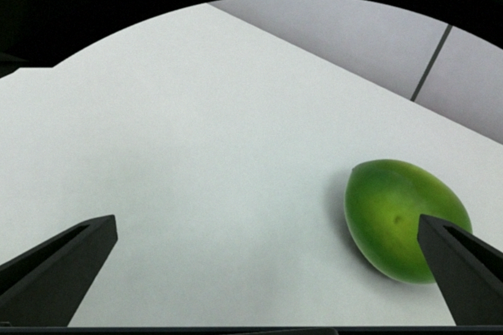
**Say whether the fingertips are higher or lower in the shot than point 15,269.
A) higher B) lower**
A

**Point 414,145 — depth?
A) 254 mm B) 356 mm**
B

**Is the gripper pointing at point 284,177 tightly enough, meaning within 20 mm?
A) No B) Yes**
A

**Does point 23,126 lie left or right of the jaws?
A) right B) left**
B

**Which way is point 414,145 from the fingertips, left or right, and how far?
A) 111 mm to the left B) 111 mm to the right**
B

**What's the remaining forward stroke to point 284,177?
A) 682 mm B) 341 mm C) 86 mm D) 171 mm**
D

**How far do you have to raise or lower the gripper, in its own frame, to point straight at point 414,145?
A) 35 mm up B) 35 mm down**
B

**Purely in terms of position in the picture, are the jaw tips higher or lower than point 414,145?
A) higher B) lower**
B

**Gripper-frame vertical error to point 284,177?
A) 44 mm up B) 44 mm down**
B

